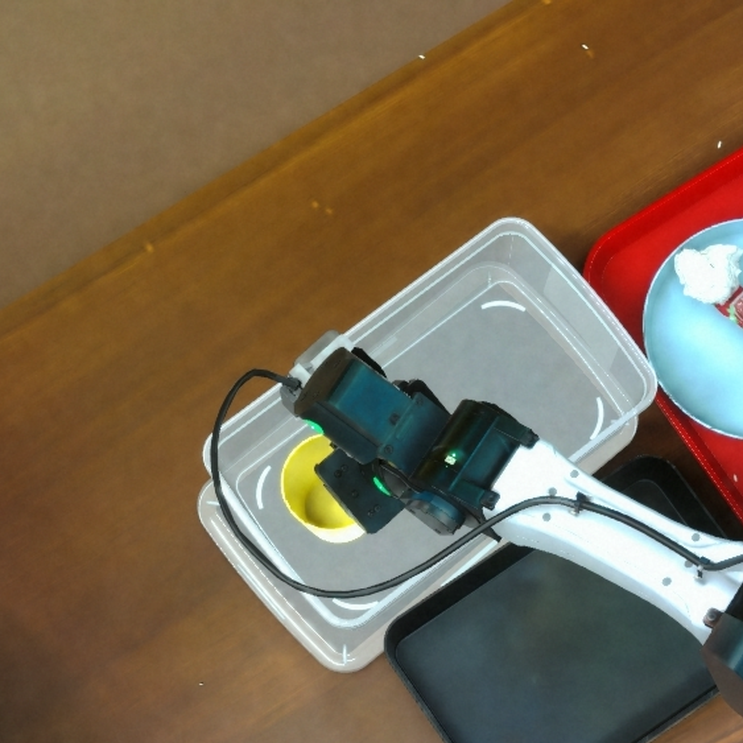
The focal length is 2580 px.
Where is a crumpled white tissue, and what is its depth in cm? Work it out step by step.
Position in the image: (704, 268)
Opposite edges: (675, 270), (737, 276)
Size in pixels = √((737 - 675)² + (276 - 270)²) = 62 px
Physical size ≈ 4.9 cm
Distance = focal length · physical size / size in pixels = 2580 · 4.9 / 62 = 203.9 cm
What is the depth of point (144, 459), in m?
2.042
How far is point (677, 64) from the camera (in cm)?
213.1
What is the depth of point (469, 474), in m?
1.678
